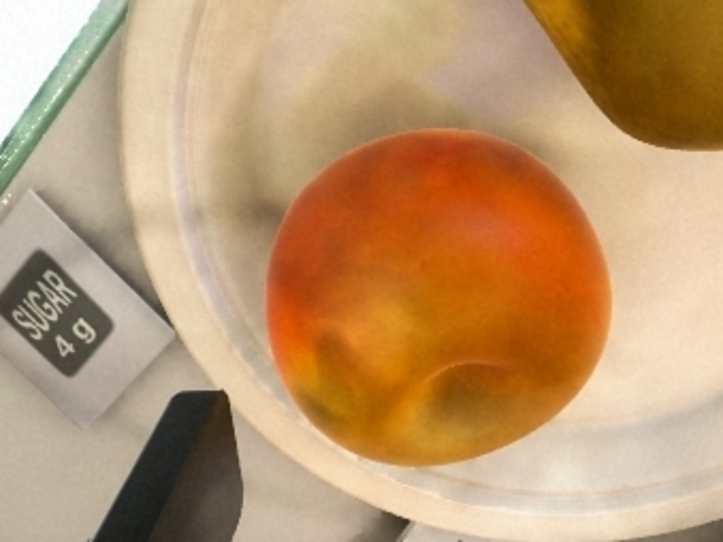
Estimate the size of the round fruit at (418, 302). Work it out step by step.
True size ≈ 6.8 cm
Edge pixels: (279, 373), (588, 218)
Size in the image = √((588 - 279)² + (373 - 218)²) = 346 px
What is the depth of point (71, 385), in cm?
23.2
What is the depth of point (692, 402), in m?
0.240
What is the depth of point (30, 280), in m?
0.219
